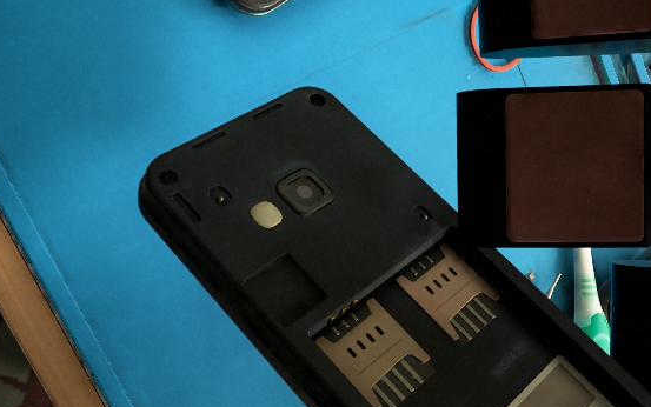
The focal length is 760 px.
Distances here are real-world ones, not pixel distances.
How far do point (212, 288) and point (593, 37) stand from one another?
0.258ft

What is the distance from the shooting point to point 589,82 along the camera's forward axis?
0.958 ft

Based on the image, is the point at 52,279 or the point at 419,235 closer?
the point at 419,235

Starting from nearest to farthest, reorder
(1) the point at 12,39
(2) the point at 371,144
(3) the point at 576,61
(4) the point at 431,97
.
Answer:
(2) the point at 371,144, (1) the point at 12,39, (4) the point at 431,97, (3) the point at 576,61

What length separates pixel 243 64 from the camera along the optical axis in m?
0.22

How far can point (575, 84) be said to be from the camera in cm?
28.9

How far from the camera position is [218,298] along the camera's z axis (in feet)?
0.46

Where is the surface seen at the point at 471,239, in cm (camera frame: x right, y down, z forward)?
(2.4, 0.6, 12.5)

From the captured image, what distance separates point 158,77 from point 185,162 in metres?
0.07

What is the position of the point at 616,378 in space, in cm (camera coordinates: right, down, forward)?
(5.5, 3.3, 14.4)

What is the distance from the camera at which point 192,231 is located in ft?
0.46

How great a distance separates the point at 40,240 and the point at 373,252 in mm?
96

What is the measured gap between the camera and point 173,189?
0.475 ft

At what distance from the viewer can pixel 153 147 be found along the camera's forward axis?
0.694 feet

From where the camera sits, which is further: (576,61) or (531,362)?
(576,61)

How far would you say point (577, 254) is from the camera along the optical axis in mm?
281

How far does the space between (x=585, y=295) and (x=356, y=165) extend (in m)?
0.15
